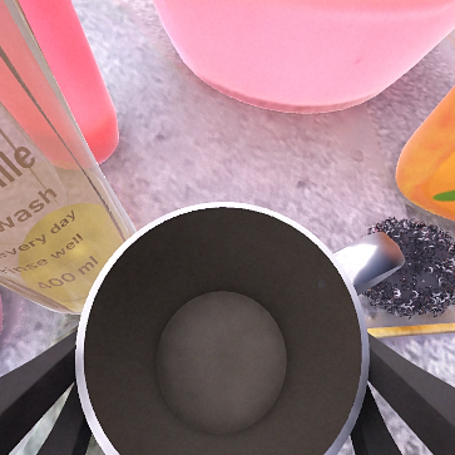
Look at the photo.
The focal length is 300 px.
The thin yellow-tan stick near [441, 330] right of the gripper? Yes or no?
Yes
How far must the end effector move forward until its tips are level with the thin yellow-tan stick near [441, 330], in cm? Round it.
5
